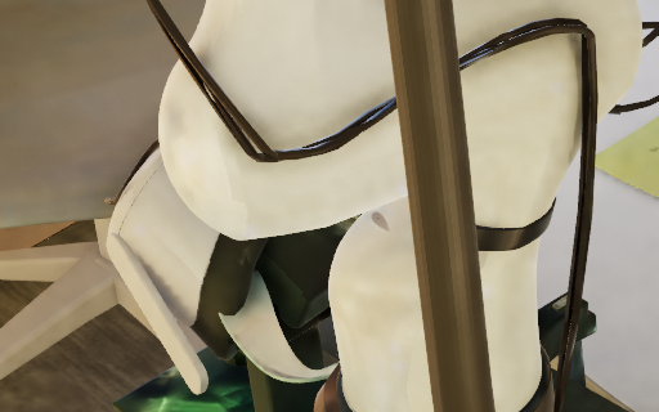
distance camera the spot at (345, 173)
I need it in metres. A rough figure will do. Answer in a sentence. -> I'd say 1.2 metres.
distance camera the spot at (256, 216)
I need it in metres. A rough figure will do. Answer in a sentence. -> I'd say 1.2 metres.
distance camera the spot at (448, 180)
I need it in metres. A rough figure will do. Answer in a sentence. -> I'd say 0.9 metres.
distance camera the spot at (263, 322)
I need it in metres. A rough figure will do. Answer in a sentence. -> I'd say 1.5 metres.
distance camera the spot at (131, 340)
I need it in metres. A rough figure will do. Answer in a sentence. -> I'd say 3.0 metres.
